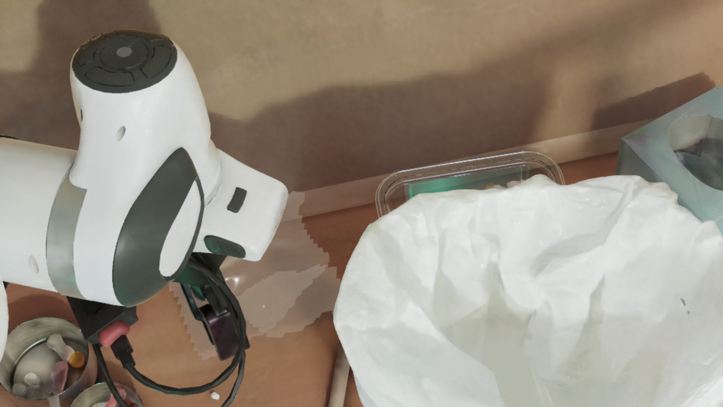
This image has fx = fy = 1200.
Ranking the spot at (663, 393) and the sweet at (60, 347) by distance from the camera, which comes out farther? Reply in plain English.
That's the sweet at (60, 347).
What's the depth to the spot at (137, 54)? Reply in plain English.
Around 0.785 m.
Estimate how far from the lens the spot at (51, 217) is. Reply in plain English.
About 0.756 m.
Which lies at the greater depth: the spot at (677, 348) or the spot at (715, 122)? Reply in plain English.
The spot at (715, 122) is more distant.
